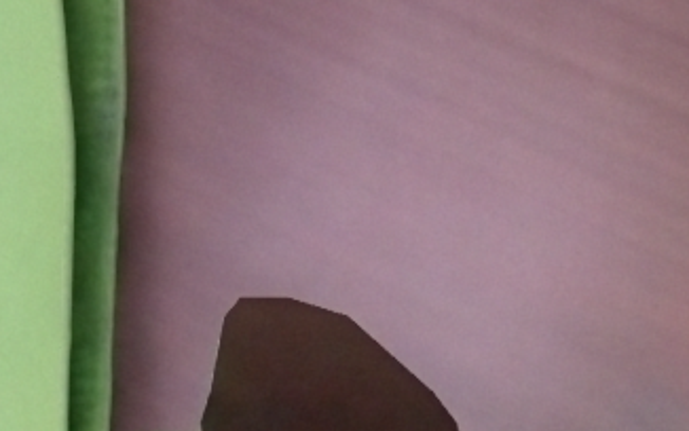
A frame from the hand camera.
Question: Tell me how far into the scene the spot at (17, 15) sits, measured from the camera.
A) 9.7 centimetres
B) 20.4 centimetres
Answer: B) 20.4 centimetres

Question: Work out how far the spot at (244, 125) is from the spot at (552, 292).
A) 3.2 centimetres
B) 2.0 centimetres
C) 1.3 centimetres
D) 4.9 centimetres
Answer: D) 4.9 centimetres

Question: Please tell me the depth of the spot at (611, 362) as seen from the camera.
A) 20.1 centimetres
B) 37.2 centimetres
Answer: A) 20.1 centimetres

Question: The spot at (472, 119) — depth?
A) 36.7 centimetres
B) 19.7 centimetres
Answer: B) 19.7 centimetres

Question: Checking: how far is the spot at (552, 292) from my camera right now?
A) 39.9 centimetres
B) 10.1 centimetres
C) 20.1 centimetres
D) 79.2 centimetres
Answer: C) 20.1 centimetres

